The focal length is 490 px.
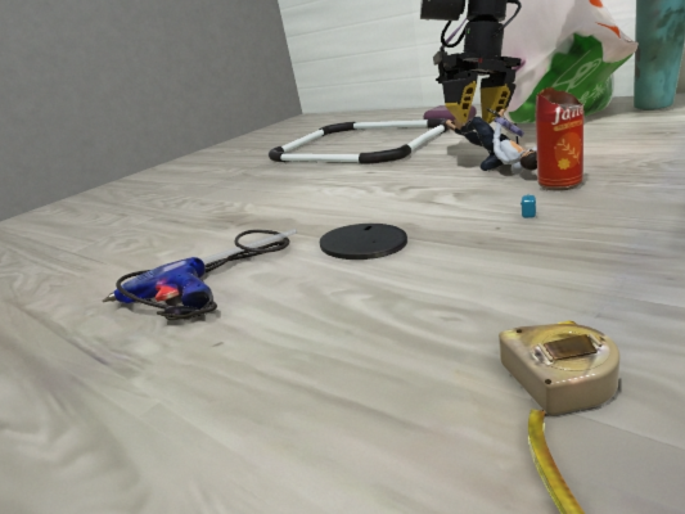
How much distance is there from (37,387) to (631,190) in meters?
0.693

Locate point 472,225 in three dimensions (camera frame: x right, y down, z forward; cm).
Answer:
(16.1, -3.9, 60.7)

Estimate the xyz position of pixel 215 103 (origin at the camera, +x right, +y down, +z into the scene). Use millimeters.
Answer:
(-370, -448, 1451)

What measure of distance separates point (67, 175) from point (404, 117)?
843 mm

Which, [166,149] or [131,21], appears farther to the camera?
[166,149]

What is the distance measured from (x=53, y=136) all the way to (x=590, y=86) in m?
1.153

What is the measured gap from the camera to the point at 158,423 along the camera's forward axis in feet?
1.267

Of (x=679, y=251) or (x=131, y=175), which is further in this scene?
(x=131, y=175)

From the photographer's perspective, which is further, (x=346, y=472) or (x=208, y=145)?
(x=208, y=145)

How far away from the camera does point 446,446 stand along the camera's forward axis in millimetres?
311

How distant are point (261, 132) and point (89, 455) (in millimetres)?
1258

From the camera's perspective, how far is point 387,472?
0.302 meters

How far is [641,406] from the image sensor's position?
30.8cm

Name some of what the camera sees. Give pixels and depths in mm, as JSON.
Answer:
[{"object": "blue glue gun", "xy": [149, 288], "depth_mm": 579}, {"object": "glue gun cable", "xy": [175, 310], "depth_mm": 523}, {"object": "red cut can", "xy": [550, 139], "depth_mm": 622}, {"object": "teal tumbler", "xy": [659, 70], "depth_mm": 890}, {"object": "beige tape measure", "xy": [546, 359], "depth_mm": 321}]

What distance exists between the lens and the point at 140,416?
39.8 cm

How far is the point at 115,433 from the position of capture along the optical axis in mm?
386

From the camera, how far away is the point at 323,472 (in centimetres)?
31.2

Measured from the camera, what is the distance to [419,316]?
1.470 feet
